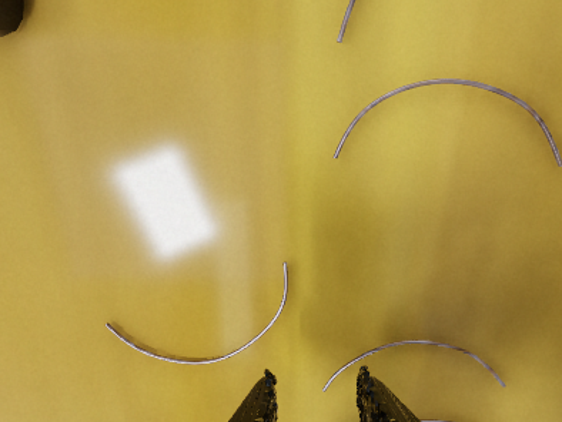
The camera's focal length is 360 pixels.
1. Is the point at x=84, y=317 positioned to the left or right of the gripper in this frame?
Confirmed: left.
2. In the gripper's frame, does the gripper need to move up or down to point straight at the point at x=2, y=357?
The gripper should go down.
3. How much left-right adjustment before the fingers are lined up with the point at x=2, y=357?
From here, 131mm left.
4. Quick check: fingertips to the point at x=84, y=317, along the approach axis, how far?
29mm forward.
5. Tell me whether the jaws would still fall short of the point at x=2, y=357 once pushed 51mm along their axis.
nope
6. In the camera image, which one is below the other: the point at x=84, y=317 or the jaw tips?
The jaw tips appear below the point at x=84, y=317 in the camera image.
